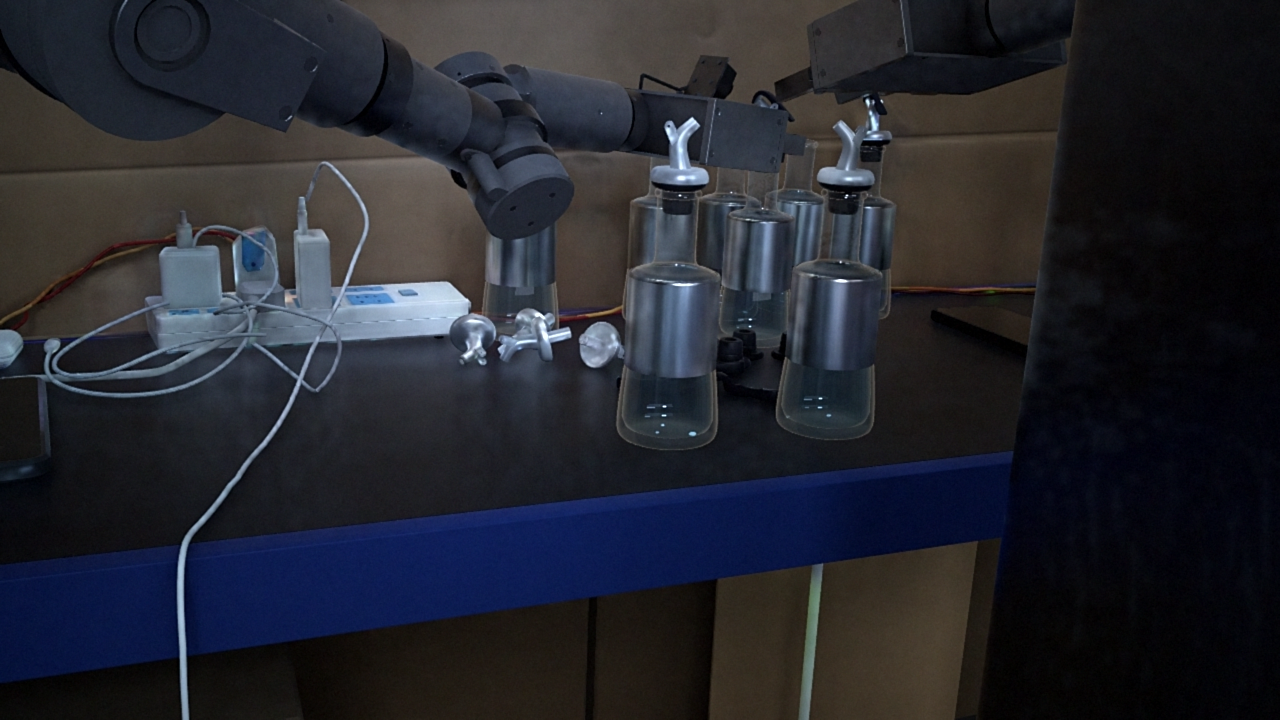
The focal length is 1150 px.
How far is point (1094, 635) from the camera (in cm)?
37.7
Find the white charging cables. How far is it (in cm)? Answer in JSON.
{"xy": [268, 293], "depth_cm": 83.8}
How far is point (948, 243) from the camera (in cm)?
117.2
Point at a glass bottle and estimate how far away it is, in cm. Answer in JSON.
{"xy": [682, 349], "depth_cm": 68.1}
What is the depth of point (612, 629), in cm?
132.7
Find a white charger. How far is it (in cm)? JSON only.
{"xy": [315, 294], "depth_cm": 87.1}
